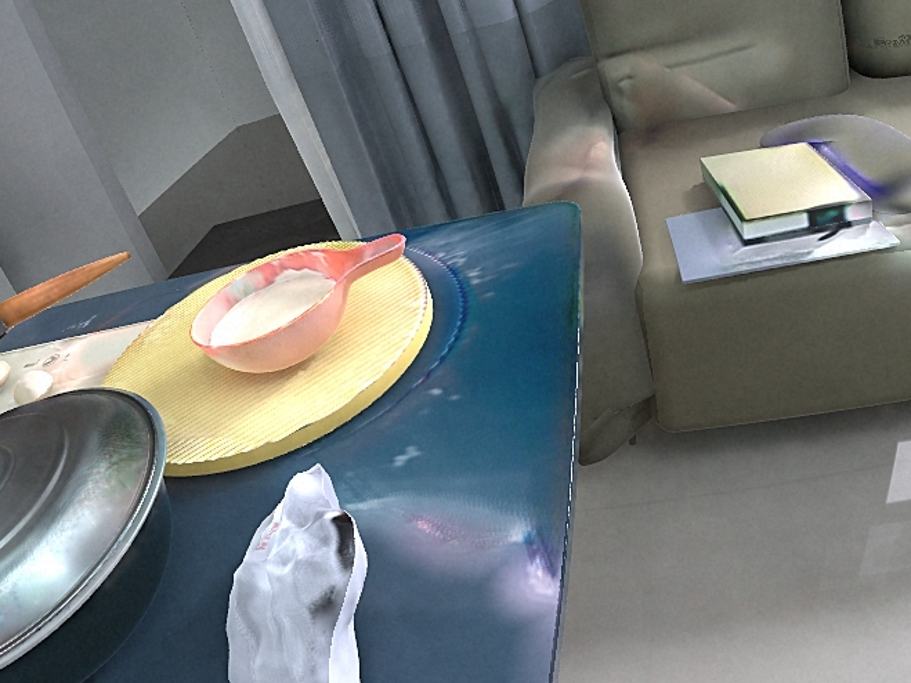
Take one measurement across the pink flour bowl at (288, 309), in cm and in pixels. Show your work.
Physical size: about 22.3 cm
Edge pixels: (208, 355), (404, 237)
Size in the image = sqrt((404 - 208)^2 + (355 - 237)^2) = 229 px
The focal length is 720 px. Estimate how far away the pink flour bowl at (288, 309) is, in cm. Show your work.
Depth = focal length * physical size / size in the image = 720 * 22.3 / 229 = 70.1 cm
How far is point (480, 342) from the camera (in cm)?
66.4
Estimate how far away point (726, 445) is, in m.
1.396
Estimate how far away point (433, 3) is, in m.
2.100
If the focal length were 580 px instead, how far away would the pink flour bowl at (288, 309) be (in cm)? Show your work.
Depth = focal length * physical size / size in the image = 580 * 22.3 / 229 = 56.5 cm
